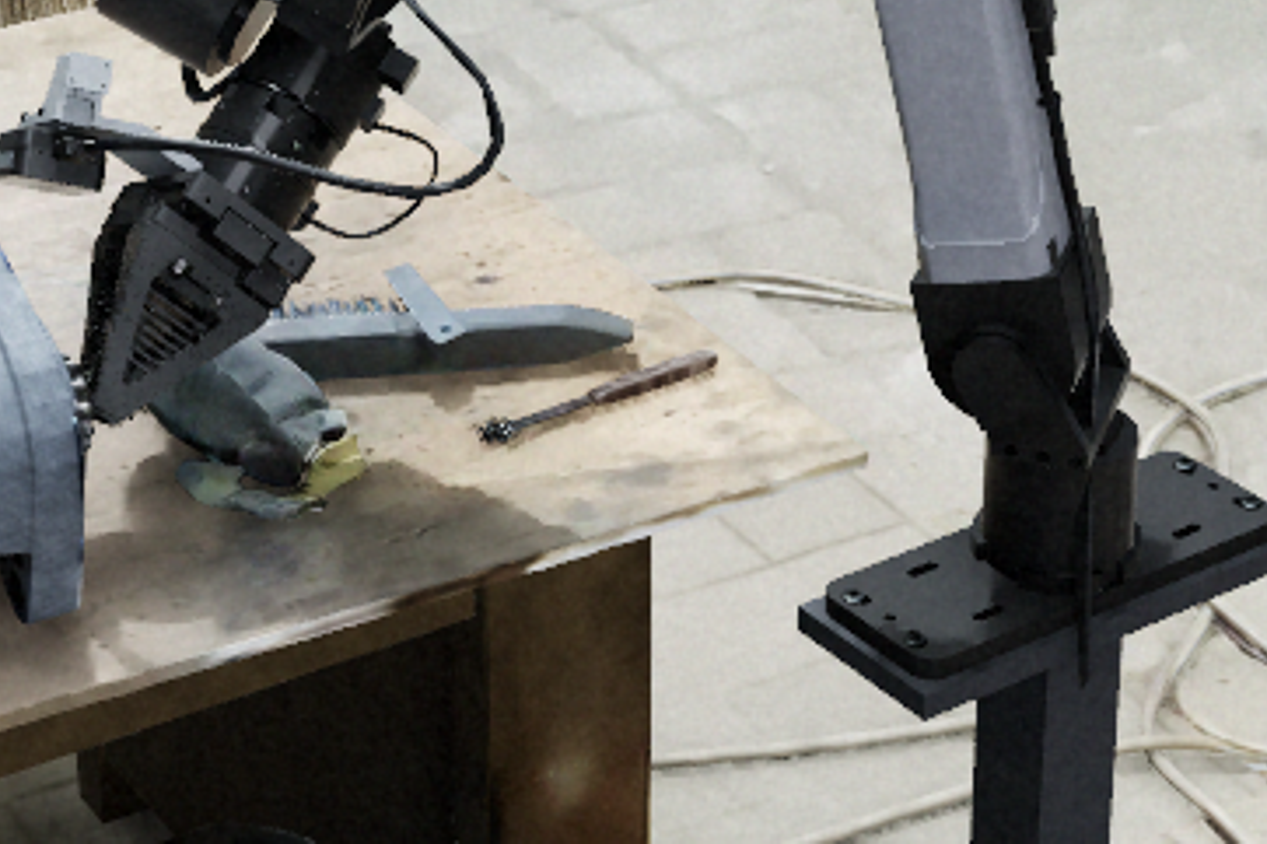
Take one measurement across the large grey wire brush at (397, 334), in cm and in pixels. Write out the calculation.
Physical size ≈ 17.7 cm
Edge pixels: (259, 342), (633, 323)
Apparent size = sqrt((633 - 259)^2 + (342 - 323)^2) = 374 px
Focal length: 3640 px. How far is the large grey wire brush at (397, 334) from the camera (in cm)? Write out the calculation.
Depth = focal length * physical size / apparent size = 3640 * 17.7 / 374 = 172.3 cm
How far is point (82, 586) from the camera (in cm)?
155.4
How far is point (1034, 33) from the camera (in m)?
1.440
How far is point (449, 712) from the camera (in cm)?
173.0
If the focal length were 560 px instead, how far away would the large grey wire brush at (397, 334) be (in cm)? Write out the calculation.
Depth = focal length * physical size / apparent size = 560 * 17.7 / 374 = 26.5 cm
